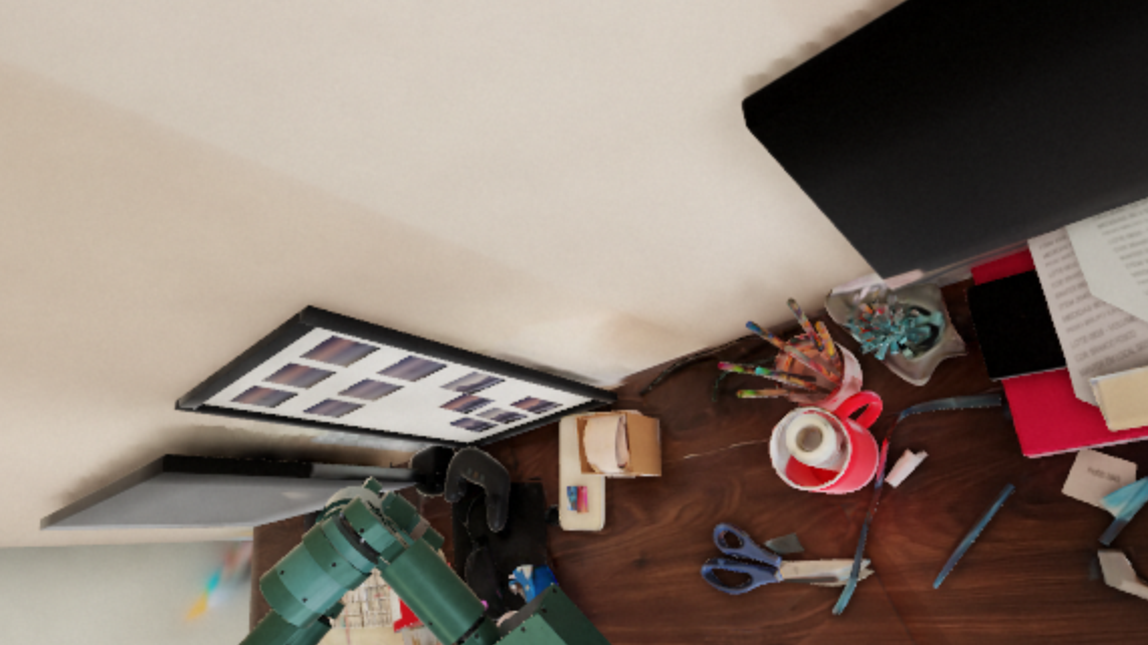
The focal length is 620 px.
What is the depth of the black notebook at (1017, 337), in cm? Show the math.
Real span ≈ 8.9 cm
Endpoints: (1001, 279), (1028, 373)
Apparent span = √((1028 - 1001)² + (373 - 279)²) = 98 px
Depth = focal length × real span / apparent span = 620 × 8.9 / 98 = 56.3 cm
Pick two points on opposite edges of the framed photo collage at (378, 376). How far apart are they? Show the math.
Real span ≈ 47.0 cm
Endpoints: (237, 357), (598, 406)
Apparent span = √((598 - 237)² + (406 - 357)²) = 364 px
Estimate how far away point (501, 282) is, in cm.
57.0
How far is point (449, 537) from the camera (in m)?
1.100
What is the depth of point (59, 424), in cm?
80.1
